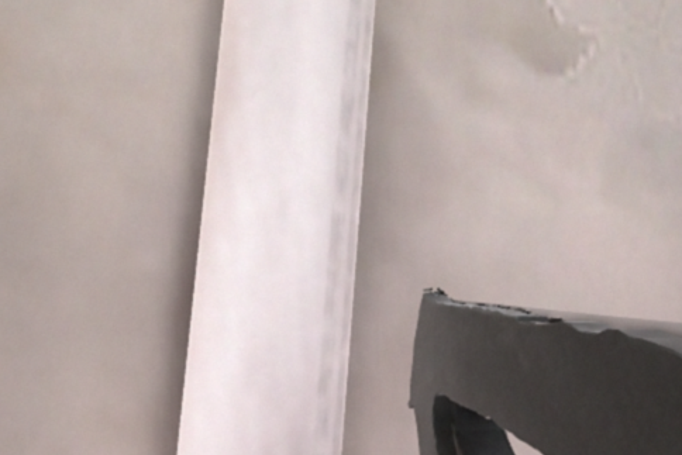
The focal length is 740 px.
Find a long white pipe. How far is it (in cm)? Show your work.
Position in the image: (255, 345)
Edges: (194, 291), (352, 303)
Span in pixels = sqrt((352 - 194)^2 + (303 - 291)^2) = 158 px
Real span: about 3.0 cm
Distance from the camera = focal length * real span / span in pixels = 740 * 3.0 / 158 = 14.1 cm
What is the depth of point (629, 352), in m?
0.042
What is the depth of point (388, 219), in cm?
16.7
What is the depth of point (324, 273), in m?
0.133
